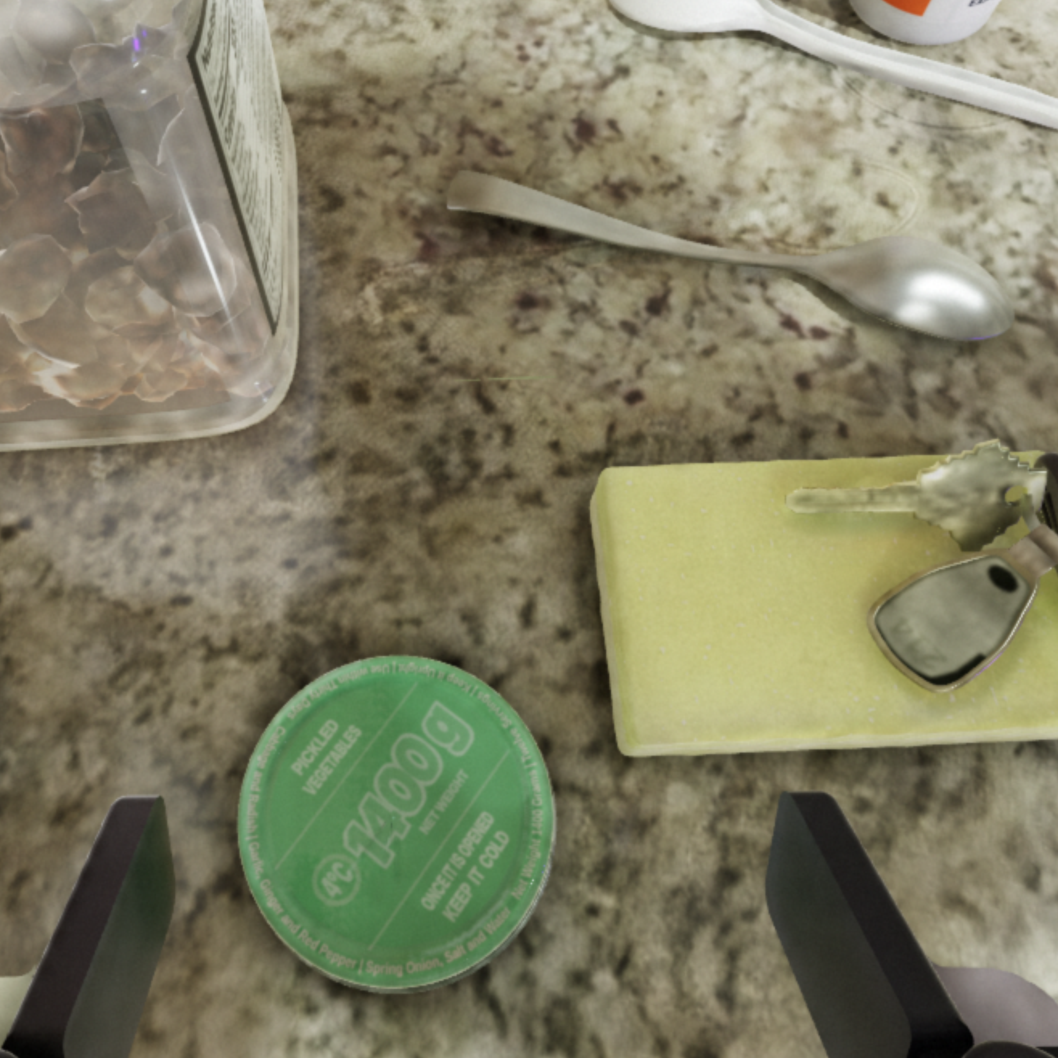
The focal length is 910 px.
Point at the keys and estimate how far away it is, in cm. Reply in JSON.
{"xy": [986, 602], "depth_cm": 20.4}
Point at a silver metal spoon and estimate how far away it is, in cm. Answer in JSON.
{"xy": [917, 290], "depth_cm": 25.8}
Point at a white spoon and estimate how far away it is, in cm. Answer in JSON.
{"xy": [680, 4], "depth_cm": 31.0}
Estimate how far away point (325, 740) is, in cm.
20.9
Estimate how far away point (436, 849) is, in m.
0.20
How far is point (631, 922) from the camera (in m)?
0.21
